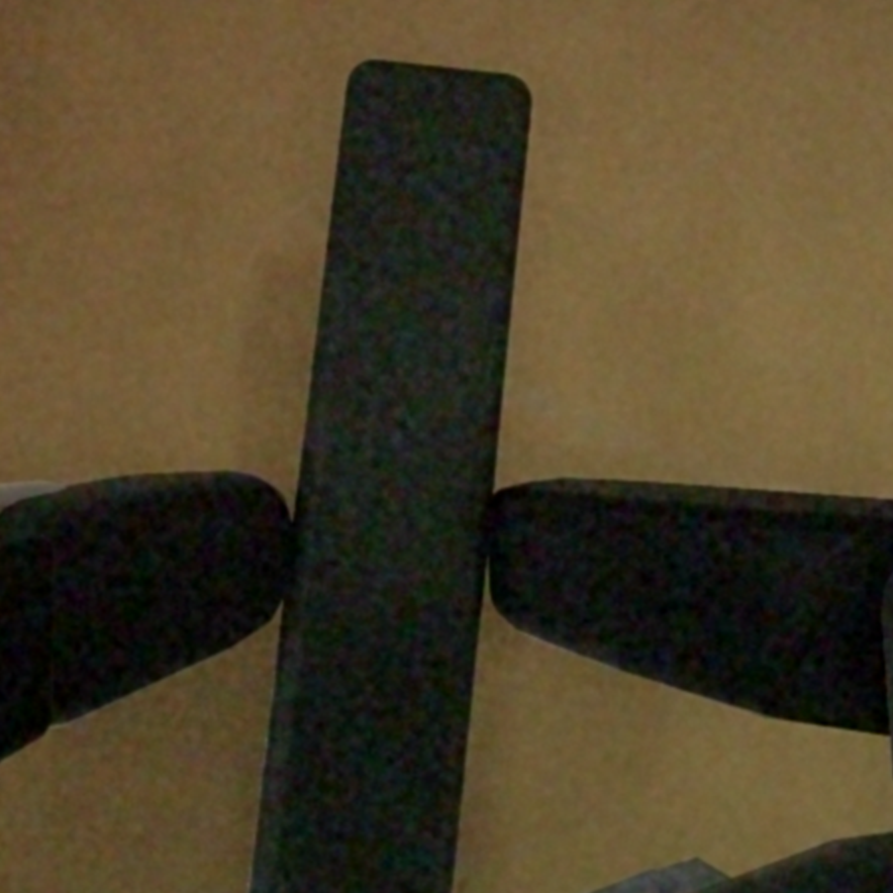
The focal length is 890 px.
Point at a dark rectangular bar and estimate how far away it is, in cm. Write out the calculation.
Position in the image: (452, 290)
Endpoints: (295, 500), (488, 522)
Size in pixels = sqrt((488 - 295)^2 + (522 - 500)^2) = 194 px
Real size ≈ 1.9 cm
Distance from the camera = focal length * real size / size in pixels = 890 * 1.9 / 194 = 8.7 cm
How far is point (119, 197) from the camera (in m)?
0.161
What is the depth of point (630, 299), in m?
0.163
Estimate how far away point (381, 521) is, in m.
0.087
